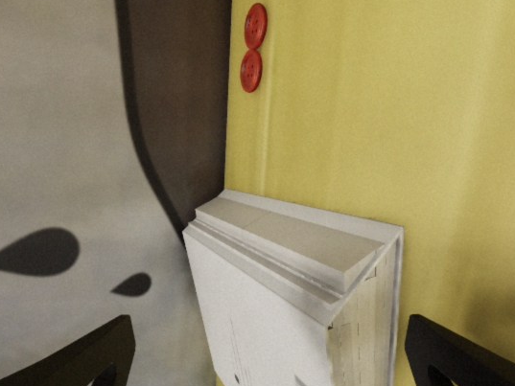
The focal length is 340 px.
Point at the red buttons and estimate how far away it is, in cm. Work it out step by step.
Location: (251, 72)
Edge pixels: (251, 48), (251, 92)
Size in pixels = 92 − 48 = 44 px
Real size ≈ 2.9 cm
Depth = focal length × real size / size in pixels = 340 × 2.9 / 44 = 22.4 cm
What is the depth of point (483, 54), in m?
0.11
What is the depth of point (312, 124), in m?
0.19
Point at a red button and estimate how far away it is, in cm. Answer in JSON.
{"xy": [256, 13], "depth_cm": 22.8}
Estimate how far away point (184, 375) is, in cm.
33.6
